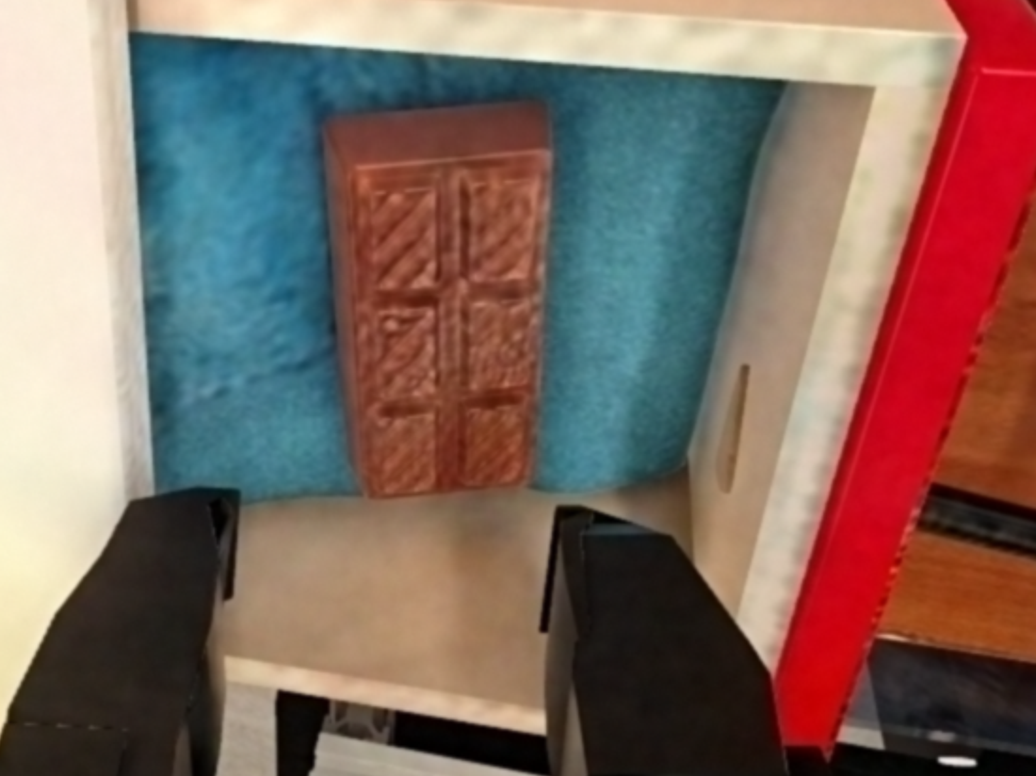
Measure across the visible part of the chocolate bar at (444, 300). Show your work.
Physical span ≈ 3.1 cm
Opposite edges: (335, 308), (545, 293)
Span in pixels = √((545 − 335)² + (308 − 293)²) = 211 px
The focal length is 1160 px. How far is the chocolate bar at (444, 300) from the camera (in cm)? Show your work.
Distance from the camera = focal length × physical span ÷ span in pixels = 1160 × 3.1 ÷ 211 = 17.0 cm
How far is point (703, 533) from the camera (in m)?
0.18
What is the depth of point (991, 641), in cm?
25.4
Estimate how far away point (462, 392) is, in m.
0.18
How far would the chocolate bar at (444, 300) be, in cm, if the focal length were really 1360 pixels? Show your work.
Distance from the camera = focal length × physical span ÷ span in pixels = 1360 × 3.1 ÷ 211 = 20.0 cm
